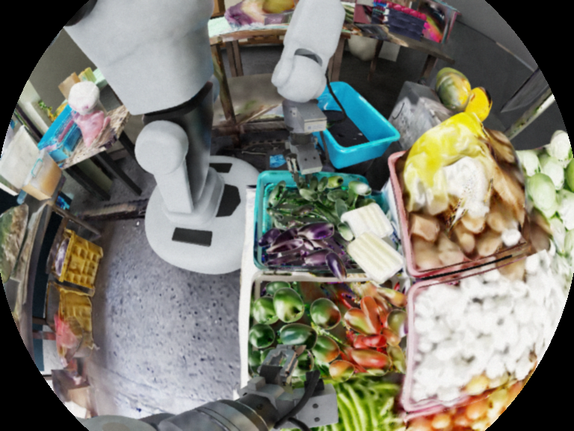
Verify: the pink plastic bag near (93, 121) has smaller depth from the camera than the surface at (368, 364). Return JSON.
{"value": false}

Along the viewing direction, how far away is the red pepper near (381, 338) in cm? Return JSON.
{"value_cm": 35.2}

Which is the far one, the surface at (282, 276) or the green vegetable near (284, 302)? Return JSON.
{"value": "surface at (282, 276)"}

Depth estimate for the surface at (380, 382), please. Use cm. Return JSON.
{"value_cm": 29.7}

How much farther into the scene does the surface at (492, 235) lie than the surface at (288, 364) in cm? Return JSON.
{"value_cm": 8.9}

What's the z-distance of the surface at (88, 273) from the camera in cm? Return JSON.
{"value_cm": 78.5}

